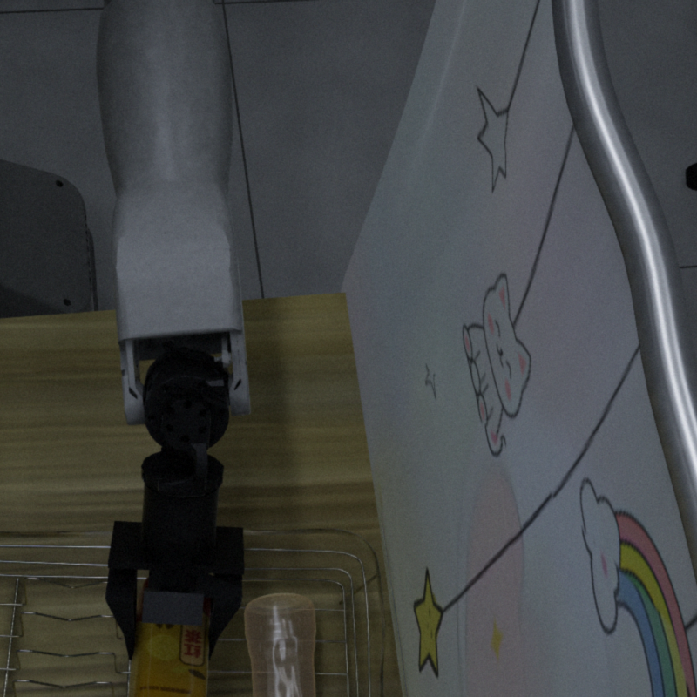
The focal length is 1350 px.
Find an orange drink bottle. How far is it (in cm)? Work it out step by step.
Location: (269, 621)
Edge pixels: (247, 645), (315, 645)
Size in the image = 315 - 247 = 68 px
True size: about 5.8 cm
Distance = focal length * true size / size in the image = 1350 * 5.8 / 68 = 115.1 cm
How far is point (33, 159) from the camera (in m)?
2.26
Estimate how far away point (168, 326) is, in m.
0.98
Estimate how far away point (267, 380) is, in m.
1.34
